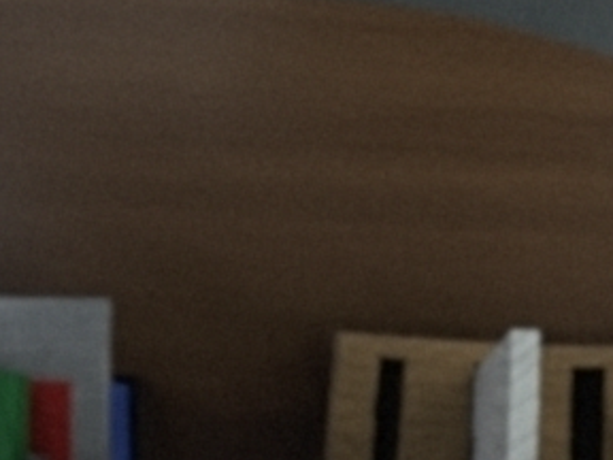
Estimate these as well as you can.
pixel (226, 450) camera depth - 10 inches.
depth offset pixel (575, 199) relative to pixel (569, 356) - 2 inches.
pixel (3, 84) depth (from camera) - 12 inches.
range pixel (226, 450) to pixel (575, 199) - 7 inches.
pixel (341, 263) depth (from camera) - 10 inches.
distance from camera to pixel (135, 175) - 11 inches.
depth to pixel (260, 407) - 10 inches.
